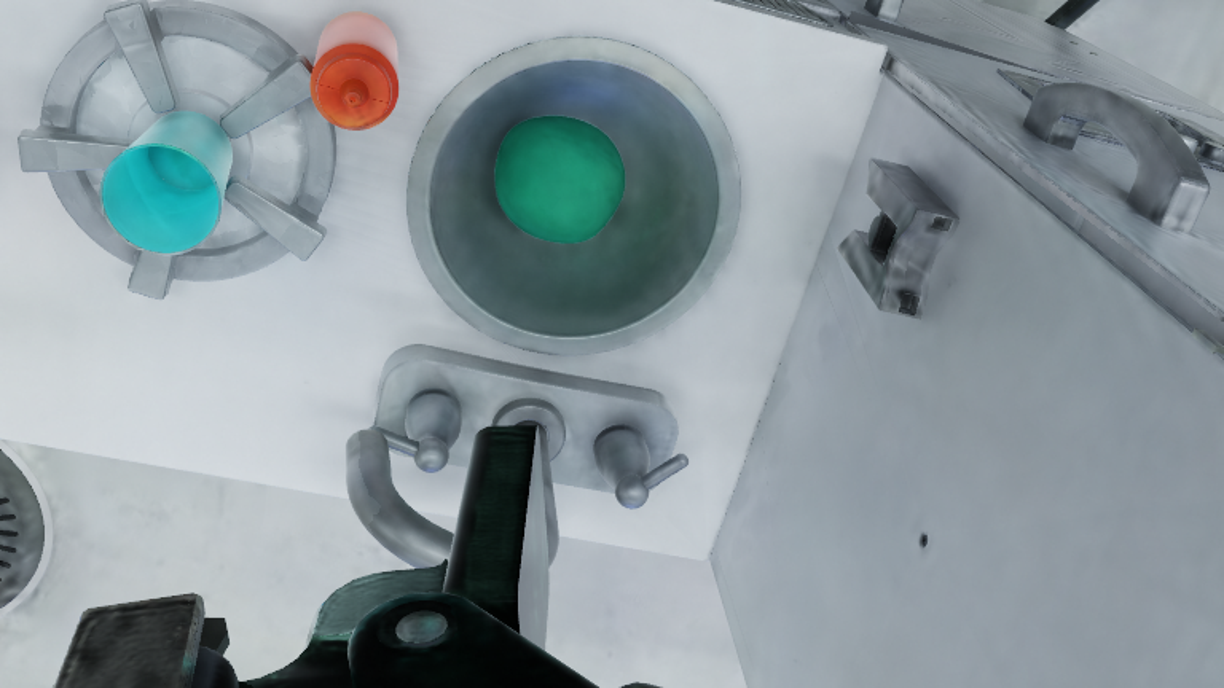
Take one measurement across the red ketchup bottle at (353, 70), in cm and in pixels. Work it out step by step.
Physical size ≈ 3.4 cm
Edge pixels: (312, 70), (398, 70)
Apparent size = 398 − 312 = 86 px
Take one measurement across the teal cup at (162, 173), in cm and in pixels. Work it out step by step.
Physical size ≈ 4.8 cm
Edge pixels: (134, 141), (213, 231)
Apparent size = √((213 − 134)² + (231 − 141)²) = 120 px
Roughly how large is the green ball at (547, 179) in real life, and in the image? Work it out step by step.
Physical size ≈ 6.7 cm
Edge pixels: (494, 179), (626, 179)
Apparent size = 626 − 494 = 132 px
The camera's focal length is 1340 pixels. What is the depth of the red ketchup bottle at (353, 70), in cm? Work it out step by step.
Distance = focal length × physical size / apparent size = 1340 × 3.4 / 86 = 53.0 cm
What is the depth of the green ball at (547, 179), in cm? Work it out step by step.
Distance = focal length × physical size / apparent size = 1340 × 6.7 / 132 = 68.0 cm
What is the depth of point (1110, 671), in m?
0.381
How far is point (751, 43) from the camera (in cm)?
63.4
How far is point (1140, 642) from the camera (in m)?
0.370
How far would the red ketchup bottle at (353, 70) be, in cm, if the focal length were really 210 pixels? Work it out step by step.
Distance = focal length × physical size / apparent size = 210 × 3.4 / 86 = 8.3 cm
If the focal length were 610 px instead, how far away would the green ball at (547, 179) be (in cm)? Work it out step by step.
Distance = focal length × physical size / apparent size = 610 × 6.7 / 132 = 31.0 cm
